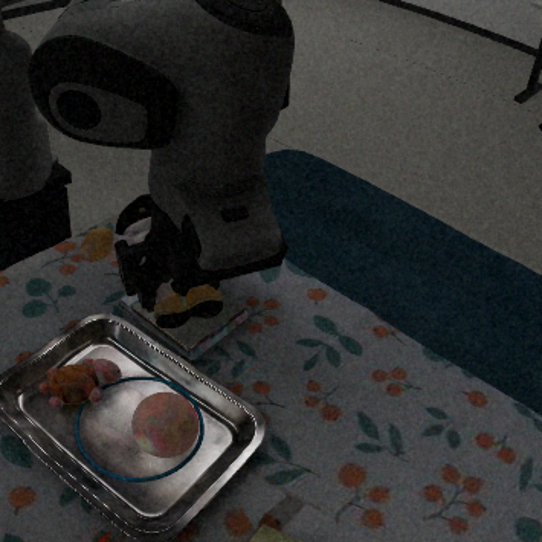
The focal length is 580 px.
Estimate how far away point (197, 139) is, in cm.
38.2
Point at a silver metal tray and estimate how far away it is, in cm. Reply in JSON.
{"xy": [162, 513], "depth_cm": 47.3}
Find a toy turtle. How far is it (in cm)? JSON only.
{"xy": [106, 371], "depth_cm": 55.9}
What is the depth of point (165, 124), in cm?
36.7
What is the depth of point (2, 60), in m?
0.706
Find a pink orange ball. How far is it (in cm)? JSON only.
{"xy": [164, 428], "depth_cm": 48.6}
